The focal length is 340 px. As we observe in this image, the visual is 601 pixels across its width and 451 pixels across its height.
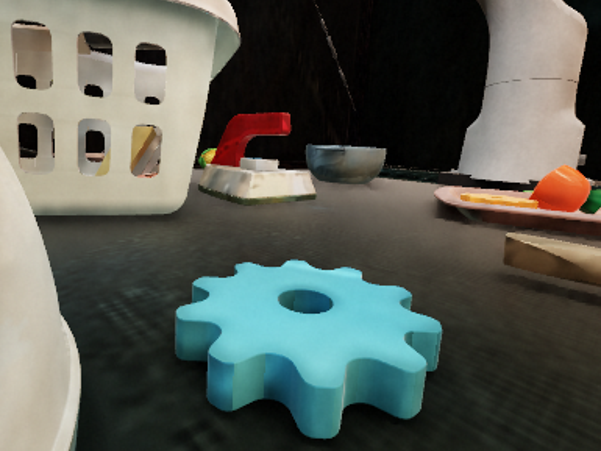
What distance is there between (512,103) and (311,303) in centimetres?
53.4

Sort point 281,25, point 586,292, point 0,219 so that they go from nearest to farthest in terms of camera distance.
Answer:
point 0,219 → point 586,292 → point 281,25

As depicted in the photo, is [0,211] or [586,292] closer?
[0,211]

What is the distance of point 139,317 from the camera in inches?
3.17

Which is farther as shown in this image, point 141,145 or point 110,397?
point 141,145

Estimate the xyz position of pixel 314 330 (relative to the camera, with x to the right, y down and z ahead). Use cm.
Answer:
(0.2, 1.9, 6.4)

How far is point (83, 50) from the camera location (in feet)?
0.767

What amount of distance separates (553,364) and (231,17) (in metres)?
0.186

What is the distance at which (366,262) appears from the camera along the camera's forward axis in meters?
0.137

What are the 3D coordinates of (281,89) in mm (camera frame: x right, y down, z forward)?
(-49, -302, 718)

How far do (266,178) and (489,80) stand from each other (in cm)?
44.5

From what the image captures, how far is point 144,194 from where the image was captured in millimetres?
176

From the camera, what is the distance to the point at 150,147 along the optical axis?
26.7 centimetres

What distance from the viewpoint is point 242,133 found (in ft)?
0.972

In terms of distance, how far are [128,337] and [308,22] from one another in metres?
0.821

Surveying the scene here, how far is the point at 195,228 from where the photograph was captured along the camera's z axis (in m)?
0.169

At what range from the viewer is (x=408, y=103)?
818mm
